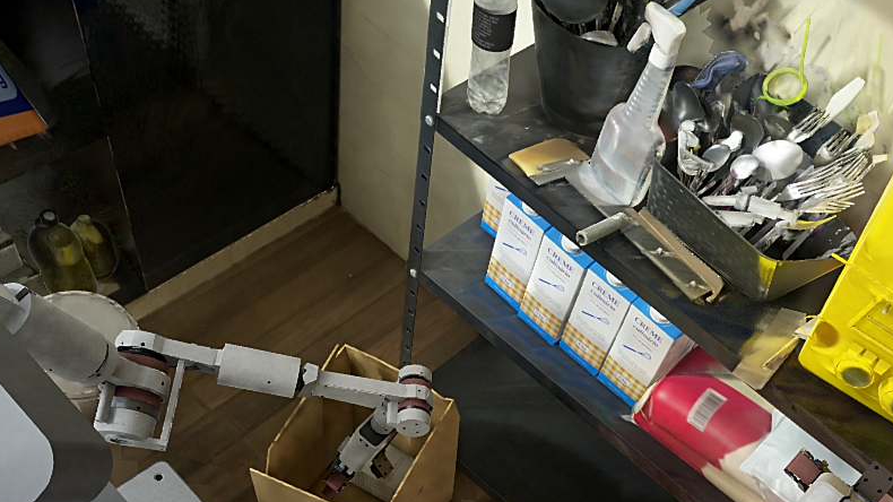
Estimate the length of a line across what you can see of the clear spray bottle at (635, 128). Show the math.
Actual size: about 7.5 cm
Opposite edges: (607, 117), (664, 139)
Size in the image = sqrt((664 - 607)^2 + (139 - 117)^2) = 61 px
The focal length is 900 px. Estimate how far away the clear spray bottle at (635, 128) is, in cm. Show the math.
Distance from the camera = focal length * actual size / size in the image = 900 * 7.5 / 61 = 110.7 cm
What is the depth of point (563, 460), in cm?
173.0
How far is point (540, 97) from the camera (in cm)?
120.1
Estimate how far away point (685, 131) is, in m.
1.02
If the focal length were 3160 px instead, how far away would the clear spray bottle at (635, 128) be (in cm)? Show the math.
Distance from the camera = focal length * actual size / size in the image = 3160 * 7.5 / 61 = 388.5 cm
